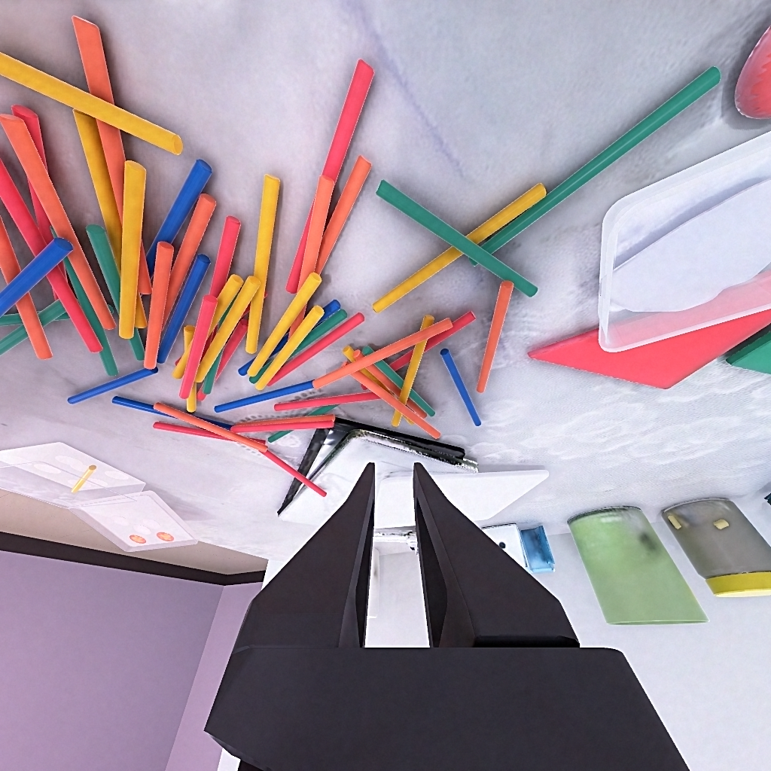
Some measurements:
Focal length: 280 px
<question>How much lateral travel brings the tool tip in line with the orange stick located at x=504, y=297? Tell me briefly.</question>
<answer>Maybe 44 mm to the right.</answer>
<question>How much lateral travel brings the tool tip in line with the green cup located at x=629, y=588? Tell me briefly.</question>
<answer>Maybe 238 mm to the right.</answer>
<question>How much lateral travel brings the tool tip in line with the green stick located at x=534, y=214? Tell me briefly.</question>
<answer>Maybe 49 mm to the right.</answer>
<question>How much lateral travel brings the tool tip in line with the spot at pixel x=528, y=499? Tell me briefly.</question>
<answer>Maybe 154 mm to the right.</answer>
<question>How much lateral travel brings the tool tip in line with the spot at pixel x=742, y=450? Tell me briefly.</question>
<answer>Maybe 291 mm to the right.</answer>
<question>How much lateral travel brings the tool tip in line with the spot at pixel x=192, y=412? Tell me briefly.</question>
<answer>Maybe 137 mm to the left.</answer>
<question>How far away along the pointing direction is the green cup located at x=629, y=588 from the gripper fingertips? Tell me briefly.</question>
<answer>54 mm ahead.</answer>
<question>How far forward, along the gripper's axis, is the orange stick located at x=504, y=297 from the tips of the jaws? Tell me briefly.</question>
<answer>Still 21 mm.</answer>
